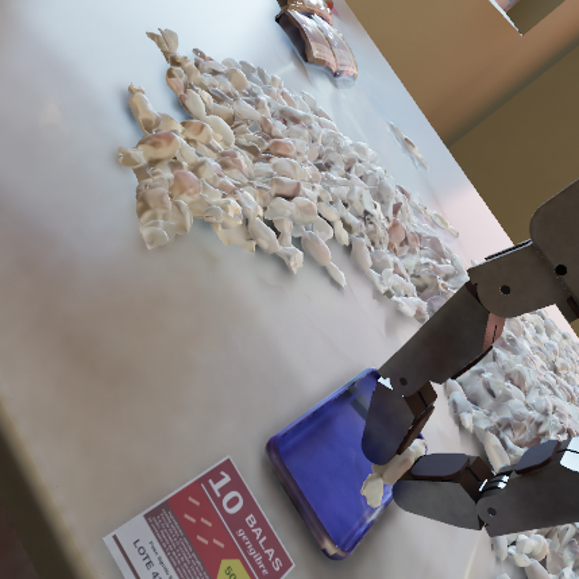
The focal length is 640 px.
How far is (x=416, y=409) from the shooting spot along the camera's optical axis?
0.36 meters

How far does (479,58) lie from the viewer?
6.849 feet

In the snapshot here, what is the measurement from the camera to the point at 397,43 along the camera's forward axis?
165.4 centimetres

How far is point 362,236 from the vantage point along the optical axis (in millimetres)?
612

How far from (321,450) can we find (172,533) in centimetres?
13.6

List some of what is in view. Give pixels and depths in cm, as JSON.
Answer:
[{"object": "candy packet", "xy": [301, 35], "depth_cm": 82.3}, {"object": "red label card", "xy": [207, 544], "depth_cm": 30.5}, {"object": "loose white candy", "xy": [219, 126], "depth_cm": 52.7}]

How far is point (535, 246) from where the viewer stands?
29.5 cm

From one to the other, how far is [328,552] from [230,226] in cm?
23.0

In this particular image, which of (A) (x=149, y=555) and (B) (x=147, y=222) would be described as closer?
(A) (x=149, y=555)

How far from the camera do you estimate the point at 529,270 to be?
30.0cm

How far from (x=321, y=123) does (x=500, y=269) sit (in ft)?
1.51

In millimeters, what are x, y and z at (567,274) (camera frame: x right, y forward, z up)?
(126, 288, 7)

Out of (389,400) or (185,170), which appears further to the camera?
(185,170)

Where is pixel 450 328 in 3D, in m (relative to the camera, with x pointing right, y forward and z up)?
(0.083, 0.331, -0.020)

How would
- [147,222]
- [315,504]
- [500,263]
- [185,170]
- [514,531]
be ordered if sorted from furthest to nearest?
[185,170]
[147,222]
[315,504]
[514,531]
[500,263]

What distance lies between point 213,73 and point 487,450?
1.374 ft

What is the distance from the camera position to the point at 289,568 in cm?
33.3

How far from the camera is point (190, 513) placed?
308 millimetres
